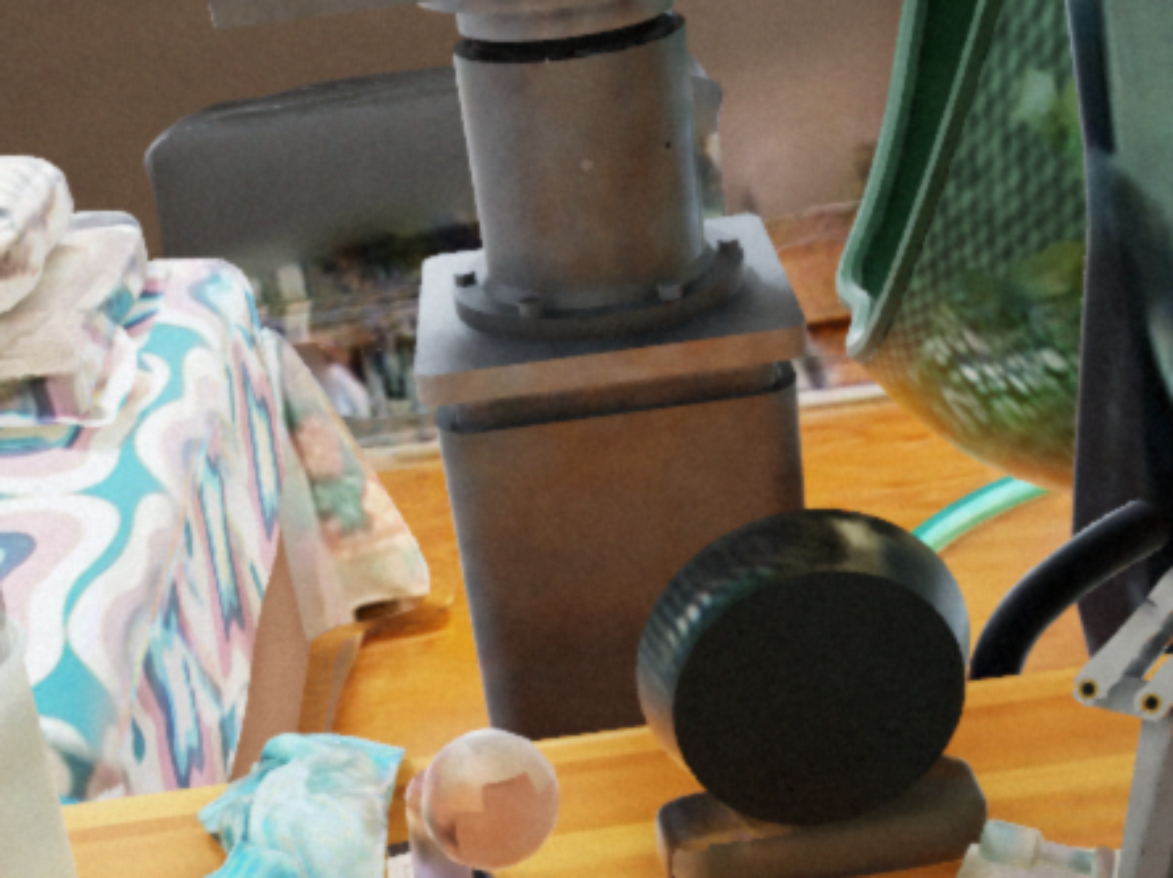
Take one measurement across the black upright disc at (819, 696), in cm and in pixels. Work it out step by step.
Actual size ≈ 10.5 cm
Endpoints: (646, 717), (966, 679)
Size in the image = sqrt((966 - 646)^2 + (717 - 679)^2) = 322 px
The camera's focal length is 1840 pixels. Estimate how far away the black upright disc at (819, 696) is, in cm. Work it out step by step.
Depth = focal length * actual size / size in the image = 1840 * 10.5 / 322 = 60.0 cm
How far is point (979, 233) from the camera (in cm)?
141.1
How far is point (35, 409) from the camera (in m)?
1.644
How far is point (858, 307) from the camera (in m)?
1.880
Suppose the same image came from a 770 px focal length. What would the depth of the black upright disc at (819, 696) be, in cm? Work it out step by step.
Depth = focal length * actual size / size in the image = 770 * 10.5 / 322 = 25.1 cm
